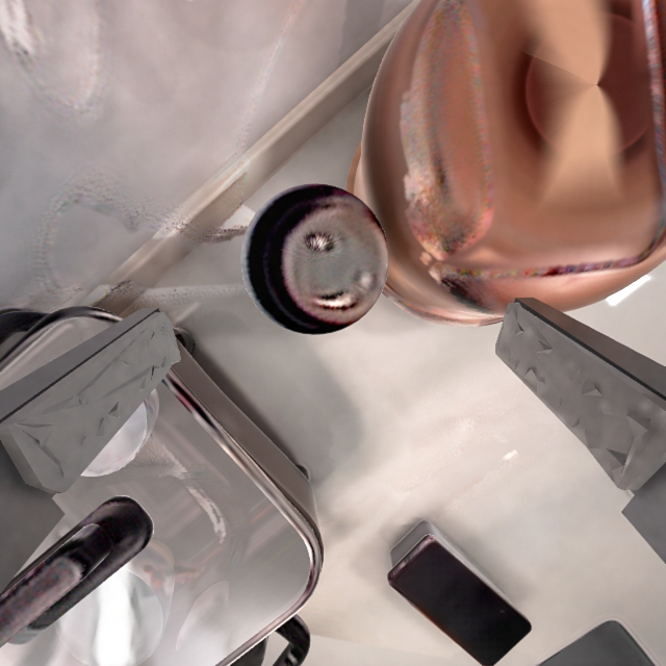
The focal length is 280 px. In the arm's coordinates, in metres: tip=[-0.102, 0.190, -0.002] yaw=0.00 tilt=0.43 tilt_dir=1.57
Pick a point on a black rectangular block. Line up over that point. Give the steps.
Black rectangular block: pixel (437, 586)
Where the gripper would land: (337, 326)
Error right in the image ≈ 0.102 m
Error up in the image ≈ -0.306 m
Image right, in the arm's axes = (cos(yaw), sin(yaw)) = (cos(0.00), sin(0.00)) = (1.000, 0.000)
Image up, in the arm's axes = (-sin(yaw), cos(yaw)) = (0.000, 1.000)
Move = error right × image right + error up × image up = 0.102 × (1.000, 0.000) + (-0.306) × (0.000, 1.000) = (0.102, -0.306) m
Goal = tip + move = (-0.102, 0.190) + (0.102, -0.306) = (0.000, -0.116) m
Distance to move = √(0.102² + (-0.306)²) = 0.323 m
Lined up before moving (within 0.02 m)? 0.323 ≥ 0.02, so no
